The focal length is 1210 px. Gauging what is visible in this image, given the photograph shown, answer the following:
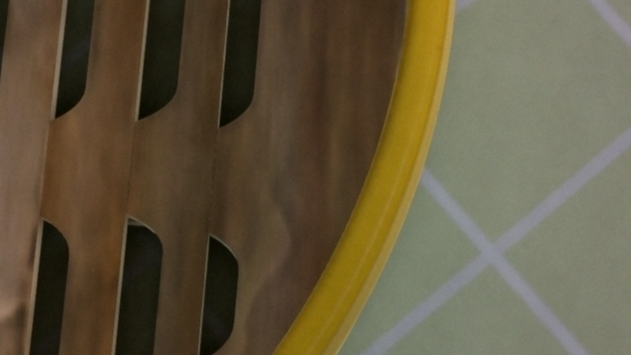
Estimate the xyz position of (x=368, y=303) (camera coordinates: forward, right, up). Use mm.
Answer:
(222, 10, -23)

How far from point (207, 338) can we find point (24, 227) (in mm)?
43

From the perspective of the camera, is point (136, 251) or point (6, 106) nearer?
point (6, 106)

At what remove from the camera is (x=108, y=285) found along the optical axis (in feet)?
0.637

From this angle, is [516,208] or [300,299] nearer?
[300,299]

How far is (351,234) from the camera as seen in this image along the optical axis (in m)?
0.157

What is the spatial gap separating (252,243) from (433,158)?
48 mm

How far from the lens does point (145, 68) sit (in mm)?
229

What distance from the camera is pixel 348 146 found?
200 millimetres

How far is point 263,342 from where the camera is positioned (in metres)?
0.193

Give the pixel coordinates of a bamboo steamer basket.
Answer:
(340, 154)

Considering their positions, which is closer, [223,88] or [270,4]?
[270,4]

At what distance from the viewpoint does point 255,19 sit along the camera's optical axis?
0.761 ft

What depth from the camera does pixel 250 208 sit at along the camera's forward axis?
0.197 metres

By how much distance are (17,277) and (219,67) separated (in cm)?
4.8

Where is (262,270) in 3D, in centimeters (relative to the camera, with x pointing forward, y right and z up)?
(19.5, -0.9, -1.5)

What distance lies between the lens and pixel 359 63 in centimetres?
20.2
